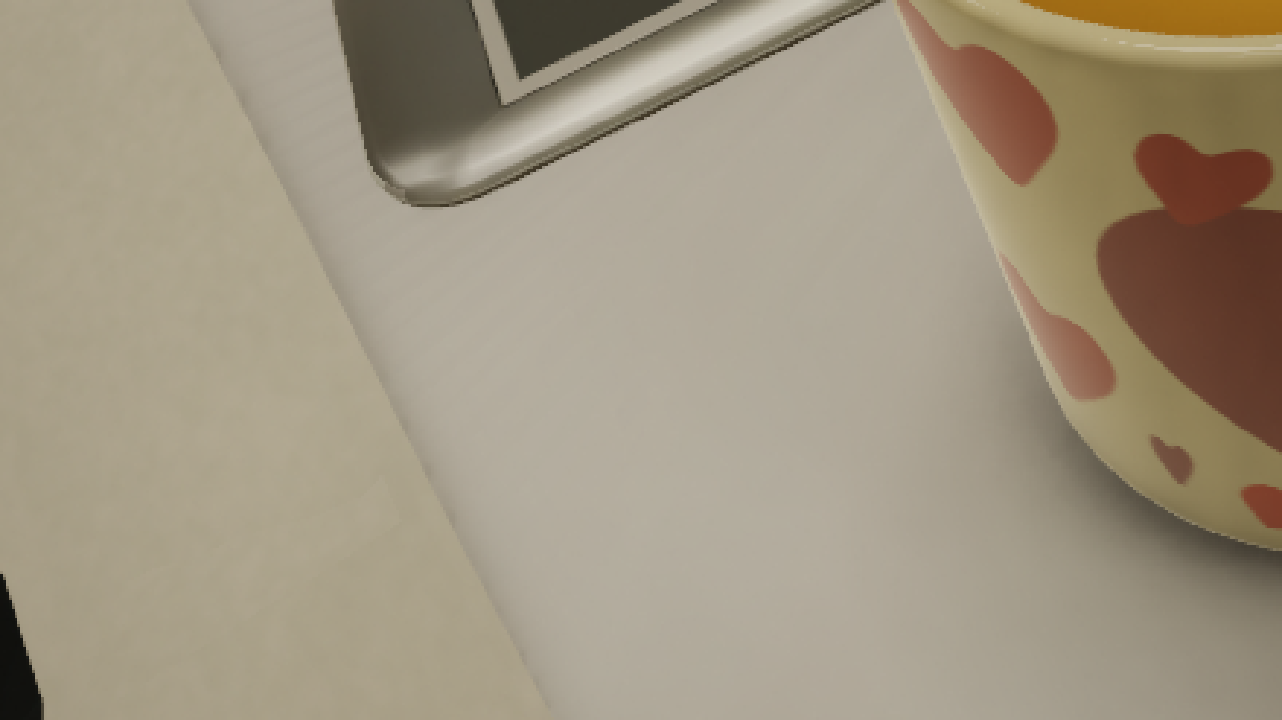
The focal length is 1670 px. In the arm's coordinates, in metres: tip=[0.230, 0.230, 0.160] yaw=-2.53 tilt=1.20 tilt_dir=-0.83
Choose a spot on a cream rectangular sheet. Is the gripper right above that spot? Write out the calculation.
Cream rectangular sheet: pixel (243, 587)
Where the gripper would land: below the picture
Error right in the picture: about -0.117 m
Error up in the picture: about 0.059 m
Picture right, in the arm's axes = (cos(yaw), sin(yaw)) = (cos(-2.53), sin(-2.53)) = (-0.819, -0.574)
Picture up, in the arm's axes = (-sin(yaw), cos(yaw)) = (0.574, -0.819)
Move = error right * picture right + error up * picture up = -0.117 * (-0.819, -0.574) + 0.059 * (0.574, -0.819) = (0.130, 0.019) m
New position = tip + move = (0.230, 0.230) + (0.130, 0.019) = (0.360, 0.249) m
Length of the move = sqrt(0.130^2 + 0.019^2) = 0.131 m
Lined up (within 0.02 m)? 0.131 >= 0.02, so no
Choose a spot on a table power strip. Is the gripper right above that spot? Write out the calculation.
Table power strip: pixel (450, 30)
Where the gripper would land: below the picture
Error right in the picture: about -0.097 m
Error up in the picture: about 0.162 m
Picture right, in the arm's axes = (cos(yaw), sin(yaw)) = (cos(-2.53), sin(-2.53)) = (-0.819, -0.574)
Picture up, in the arm's axes = (-sin(yaw), cos(yaw)) = (0.574, -0.819)
Move = error right * picture right + error up * picture up = -0.097 * (-0.819, -0.574) + 0.162 * (0.574, -0.819) = (0.172, -0.077) m
New position = tip + move = (0.230, 0.230) + (0.172, -0.077) = (0.402, 0.153) m
Length of the move = sqrt(0.172^2 + (-0.077)^2) = 0.188 m
Lined up (within 0.02 m)? 0.188 >= 0.02, so no
